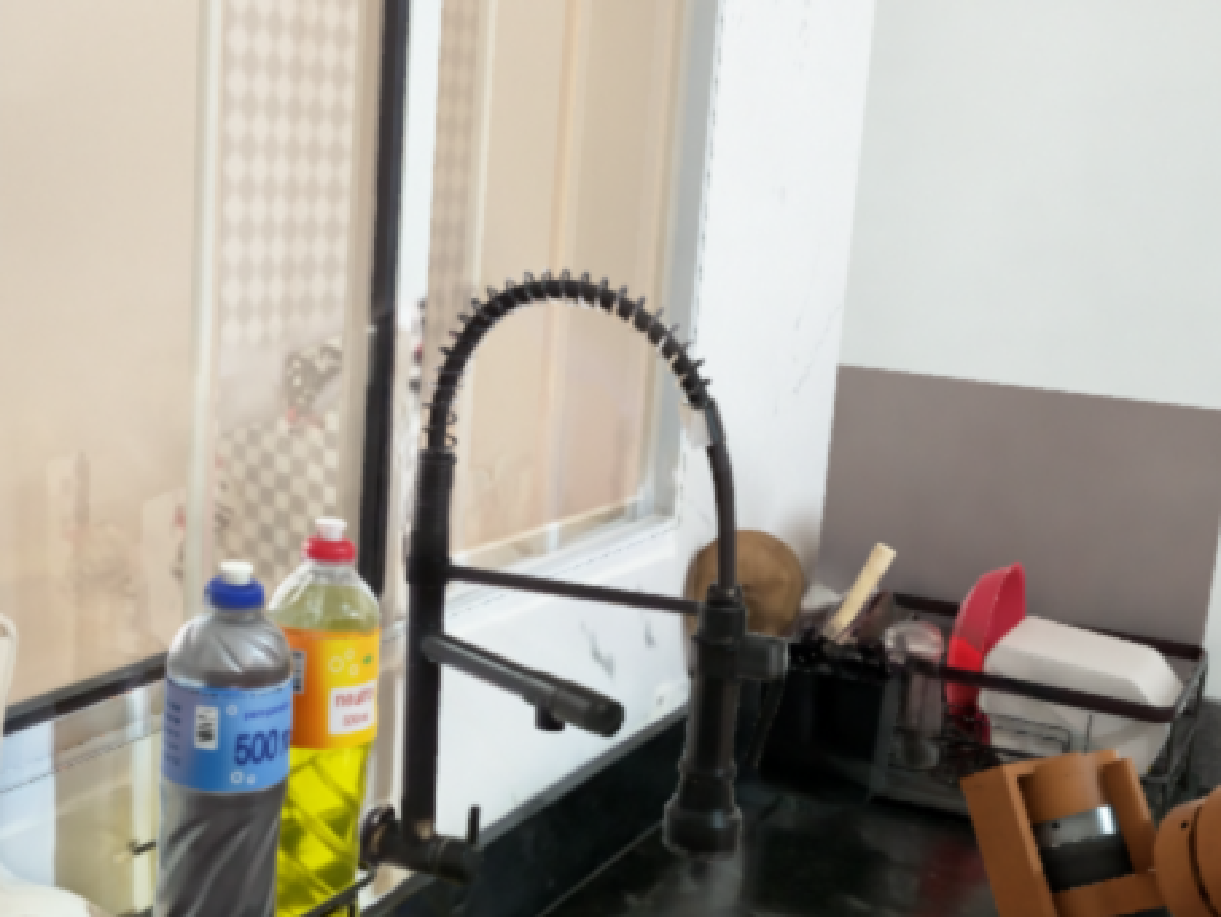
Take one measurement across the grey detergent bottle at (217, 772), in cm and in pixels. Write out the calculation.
True size: about 6.4 cm
Edge pixels: (161, 769), (287, 776)
Size in pixels = sqrt((287 - 161)^2 + (776 - 769)^2) = 126 px
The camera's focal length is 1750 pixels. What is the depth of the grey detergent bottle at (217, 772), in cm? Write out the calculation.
Distance from the camera = focal length * true size / size in pixels = 1750 * 6.4 / 126 = 88.9 cm
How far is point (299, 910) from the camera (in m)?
0.966
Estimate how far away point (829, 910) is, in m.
1.550
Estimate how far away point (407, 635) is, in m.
1.198
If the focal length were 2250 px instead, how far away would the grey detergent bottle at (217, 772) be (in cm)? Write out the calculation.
Distance from the camera = focal length * true size / size in pixels = 2250 * 6.4 / 126 = 114.3 cm
